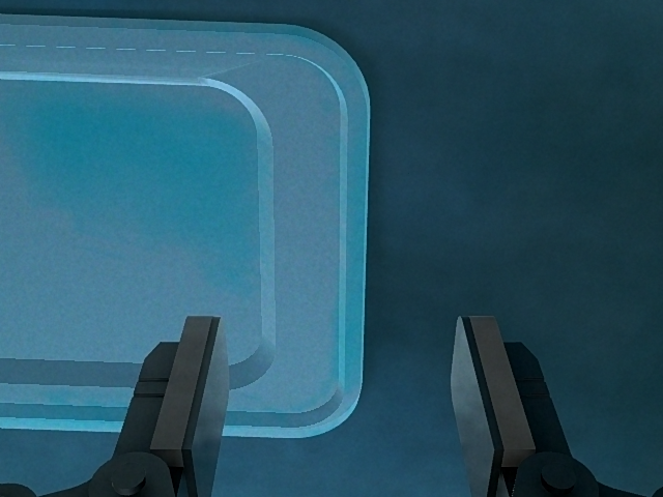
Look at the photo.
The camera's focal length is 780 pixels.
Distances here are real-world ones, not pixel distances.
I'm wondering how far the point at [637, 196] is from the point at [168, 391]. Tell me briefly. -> Around 12.4 centimetres.
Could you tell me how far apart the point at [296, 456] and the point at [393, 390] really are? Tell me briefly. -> Around 3.9 centimetres.
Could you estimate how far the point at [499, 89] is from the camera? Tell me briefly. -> That's 17.6 centimetres.
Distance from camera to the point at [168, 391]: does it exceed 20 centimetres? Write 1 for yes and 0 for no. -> 0
